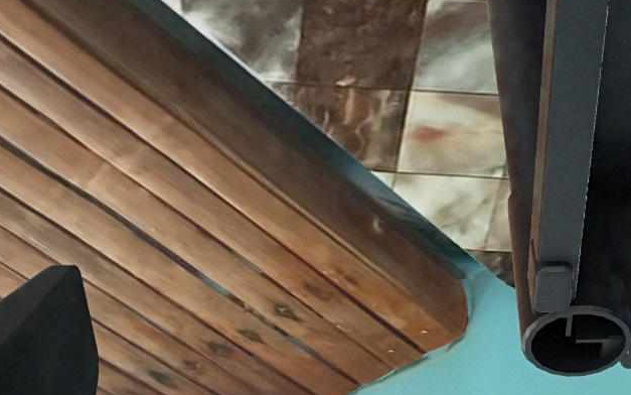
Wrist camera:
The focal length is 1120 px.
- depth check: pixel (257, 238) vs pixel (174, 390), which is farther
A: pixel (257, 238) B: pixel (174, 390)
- B
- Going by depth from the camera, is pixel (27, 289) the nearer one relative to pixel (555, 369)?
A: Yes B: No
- A
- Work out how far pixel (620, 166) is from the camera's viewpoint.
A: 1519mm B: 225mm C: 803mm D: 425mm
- B
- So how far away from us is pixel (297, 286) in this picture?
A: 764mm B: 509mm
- A
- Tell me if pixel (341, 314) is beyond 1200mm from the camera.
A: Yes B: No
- B
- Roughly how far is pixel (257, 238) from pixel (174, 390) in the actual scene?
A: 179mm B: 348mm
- A
